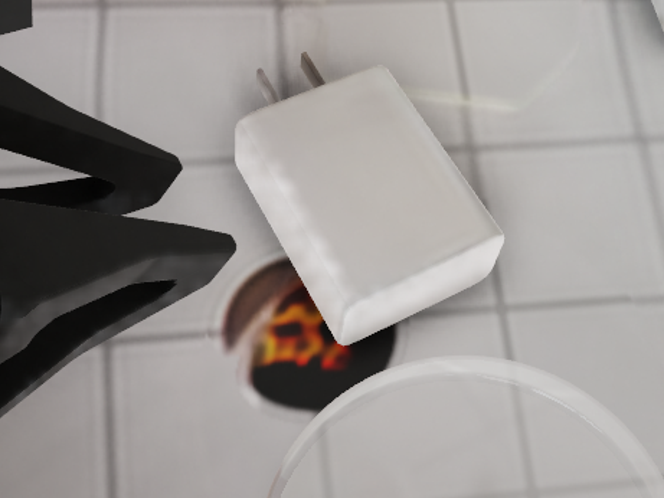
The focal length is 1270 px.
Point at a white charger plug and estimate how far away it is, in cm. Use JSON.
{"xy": [356, 218], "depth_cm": 30.2}
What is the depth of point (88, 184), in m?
0.27
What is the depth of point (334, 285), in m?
0.29
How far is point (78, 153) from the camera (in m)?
0.25
